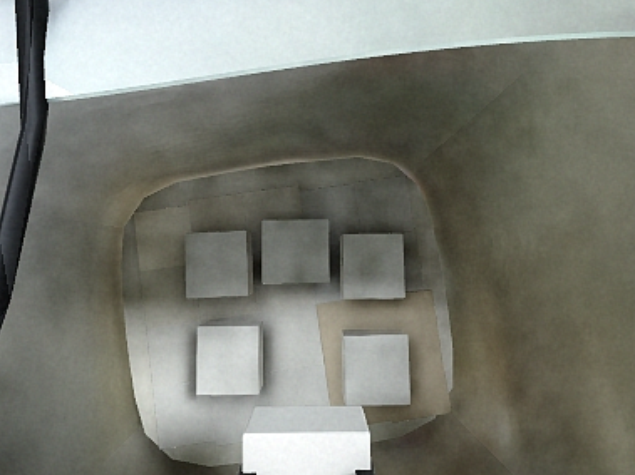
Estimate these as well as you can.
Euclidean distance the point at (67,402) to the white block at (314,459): 18.4 cm
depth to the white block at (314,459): 14.2 cm
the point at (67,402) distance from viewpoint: 24.7 cm
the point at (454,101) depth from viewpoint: 22.2 cm
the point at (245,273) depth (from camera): 29.5 cm
